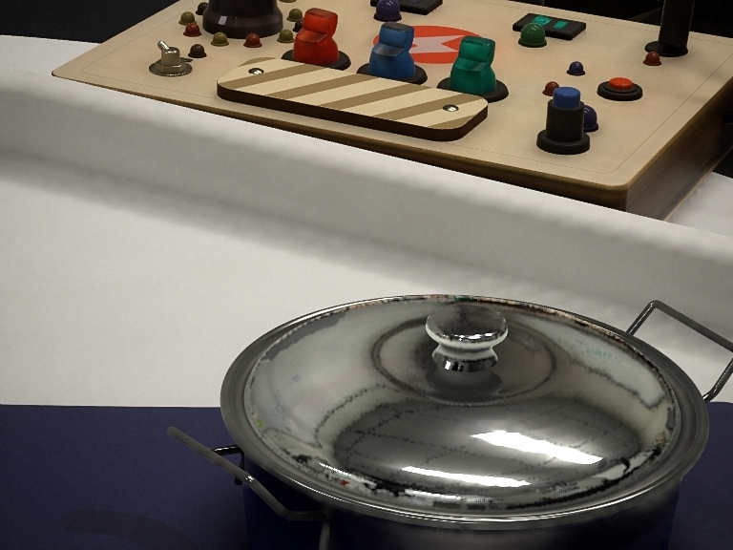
Q: Tell me how far into the scene the point at x=214, y=67 sits, measured from the camera. Measure in millimetres. Leave out the unit.
A: 765
Q: what is distance of the point at x=501, y=198 to the camera
Measure in millimetres. Leave out the unit.
A: 666
Q: Depth to the point at x=125, y=454, please. Measure in millimetres. Leave out the unit.
A: 533
Q: distance camera the point at x=203, y=401
Measure in millimetres. Leave out the unit.
A: 605
Q: In three-dimensional space, how far apart are the point at x=125, y=454 and the point at x=203, y=401 in millimetres? Leave out the unit.
A: 73
Q: How distant is the point at x=501, y=198 from the point at x=521, y=116 in millimetres? Leave out the unit.
A: 73
Q: How long would a straight line from the point at x=50, y=452 to the point at x=214, y=67 be in millimetres? Leave out the unit.
A: 257
Q: What distance separates the point at x=521, y=116 from the camera in millimetres? Leave out the unit.
A: 734
